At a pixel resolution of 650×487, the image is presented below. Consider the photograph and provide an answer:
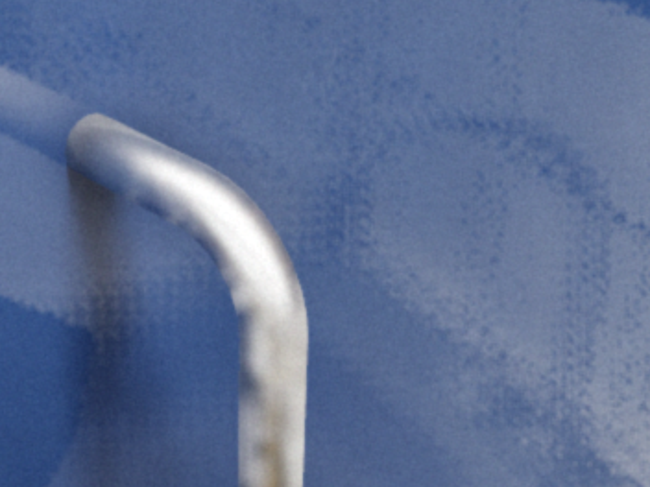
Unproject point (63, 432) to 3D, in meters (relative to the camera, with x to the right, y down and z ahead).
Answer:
(-0.031, 0.022, 0.170)

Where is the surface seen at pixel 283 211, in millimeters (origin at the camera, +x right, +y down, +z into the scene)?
(-5, -4, 186)

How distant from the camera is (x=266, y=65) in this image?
0.17 metres

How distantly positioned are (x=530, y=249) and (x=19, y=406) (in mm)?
105

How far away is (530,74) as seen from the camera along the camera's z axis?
219 mm

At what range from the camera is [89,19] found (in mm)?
148

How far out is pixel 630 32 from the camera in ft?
0.78

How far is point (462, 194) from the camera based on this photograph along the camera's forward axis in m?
0.22

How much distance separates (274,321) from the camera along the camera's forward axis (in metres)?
0.14

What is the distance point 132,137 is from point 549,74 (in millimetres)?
93

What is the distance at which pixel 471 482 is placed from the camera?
10.11 inches

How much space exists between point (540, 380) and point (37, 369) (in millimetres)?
122

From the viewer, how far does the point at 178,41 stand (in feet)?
0.52

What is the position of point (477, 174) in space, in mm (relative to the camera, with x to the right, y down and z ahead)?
(23, -10, 218)

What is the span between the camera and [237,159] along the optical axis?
0.573ft
